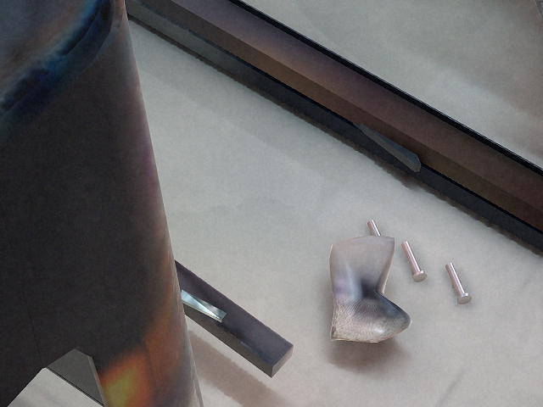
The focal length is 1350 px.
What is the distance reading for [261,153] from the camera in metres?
0.975

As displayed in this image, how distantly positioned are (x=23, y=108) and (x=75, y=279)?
0.080 m

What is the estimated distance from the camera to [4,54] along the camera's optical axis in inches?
13.84

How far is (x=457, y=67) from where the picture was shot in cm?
103.7

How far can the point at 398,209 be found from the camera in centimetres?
95.4

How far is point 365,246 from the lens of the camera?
34.09 inches

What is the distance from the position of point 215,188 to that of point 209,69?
0.365 ft

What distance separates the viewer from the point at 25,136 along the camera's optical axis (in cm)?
35.0

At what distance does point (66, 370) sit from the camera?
719mm

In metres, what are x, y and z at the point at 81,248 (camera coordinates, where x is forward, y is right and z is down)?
(0.404, -0.057, 0.014)

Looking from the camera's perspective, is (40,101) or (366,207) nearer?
(40,101)

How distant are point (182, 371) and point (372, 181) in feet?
1.519

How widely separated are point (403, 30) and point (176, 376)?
59.3 centimetres

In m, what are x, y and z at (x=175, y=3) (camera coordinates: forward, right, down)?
(0.991, -0.071, -0.146)

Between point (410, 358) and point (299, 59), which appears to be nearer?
point (410, 358)

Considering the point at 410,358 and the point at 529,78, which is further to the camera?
the point at 529,78

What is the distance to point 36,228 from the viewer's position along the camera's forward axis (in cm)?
37.6
